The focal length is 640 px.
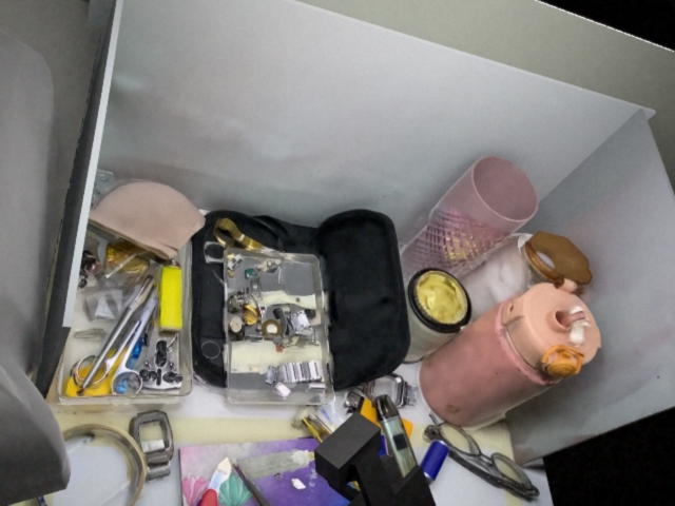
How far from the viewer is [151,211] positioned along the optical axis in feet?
2.050

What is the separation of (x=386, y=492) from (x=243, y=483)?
0.204m

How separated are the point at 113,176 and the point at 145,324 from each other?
0.510 ft

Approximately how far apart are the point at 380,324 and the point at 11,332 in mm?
412

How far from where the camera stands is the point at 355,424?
42.8cm

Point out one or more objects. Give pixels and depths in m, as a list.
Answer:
- yellow lighter (168, 284): 0.628 m
- dark grey tweezers (261, 500): 0.578 m
- pink textured plastic container (456, 221): 0.640 m
- clear parts tray (300, 269): 0.713 m
- pink water bottle (479, 382): 0.630 m

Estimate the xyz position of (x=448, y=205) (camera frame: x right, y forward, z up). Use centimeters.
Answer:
(11.3, 64.7, 4.9)

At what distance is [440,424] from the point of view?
699 millimetres

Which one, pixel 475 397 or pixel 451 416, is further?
pixel 451 416

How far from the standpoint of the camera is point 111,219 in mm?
604

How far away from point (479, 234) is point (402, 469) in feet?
0.812

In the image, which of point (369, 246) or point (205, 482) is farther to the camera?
point (369, 246)

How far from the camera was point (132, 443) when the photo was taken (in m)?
0.553

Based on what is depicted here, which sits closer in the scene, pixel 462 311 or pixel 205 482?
pixel 205 482

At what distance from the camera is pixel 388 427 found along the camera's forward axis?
65.1 cm

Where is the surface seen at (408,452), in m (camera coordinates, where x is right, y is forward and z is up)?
(0.072, 0.647, -0.203)

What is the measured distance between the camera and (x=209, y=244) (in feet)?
2.259

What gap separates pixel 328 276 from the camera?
2.331 ft
